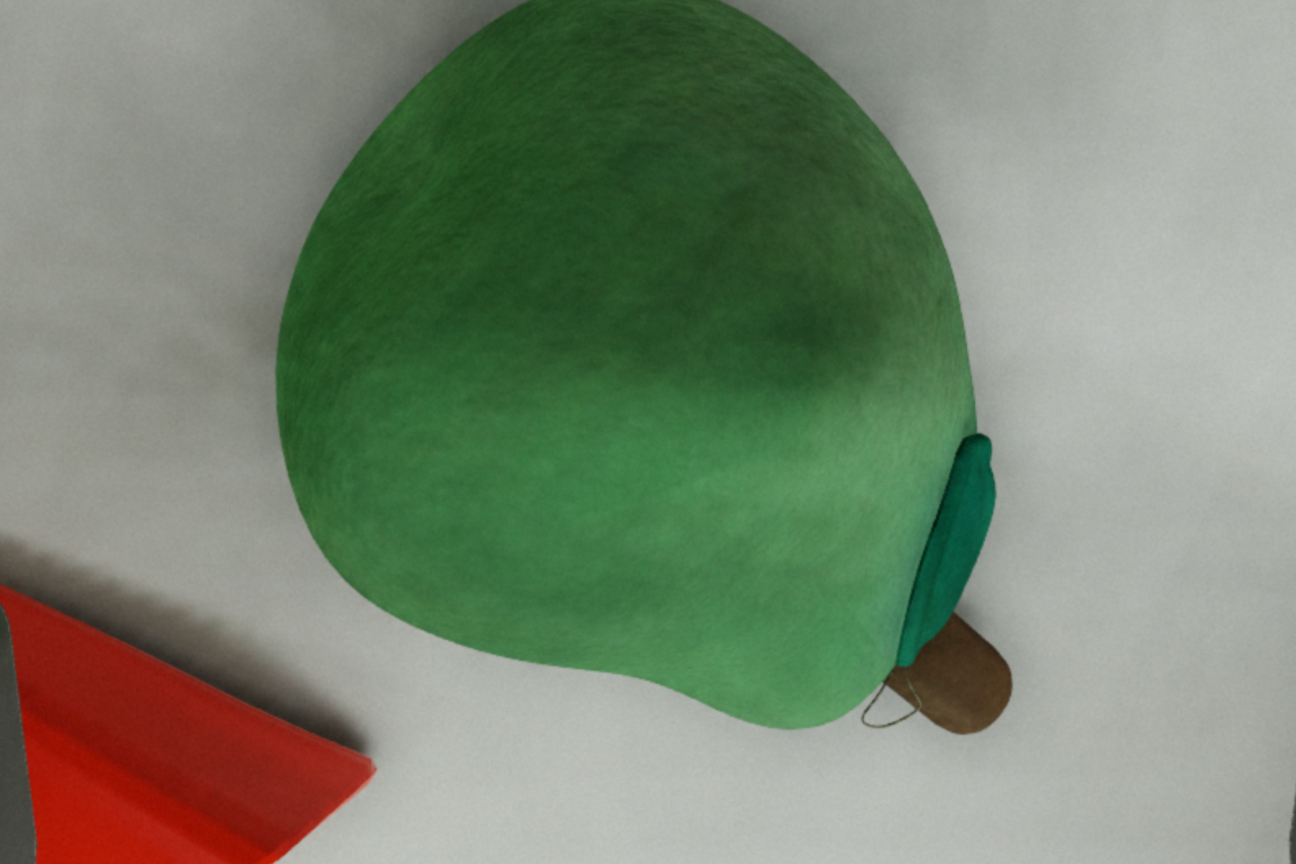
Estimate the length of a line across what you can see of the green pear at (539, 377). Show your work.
True size ≈ 6.1 cm
Edges: (276, 400), (967, 341)
Size in pixels = √((967 − 276)² + (400 − 341)²) = 694 px
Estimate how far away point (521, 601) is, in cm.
12.8
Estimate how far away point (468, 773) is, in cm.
20.2
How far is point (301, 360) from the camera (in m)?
0.13
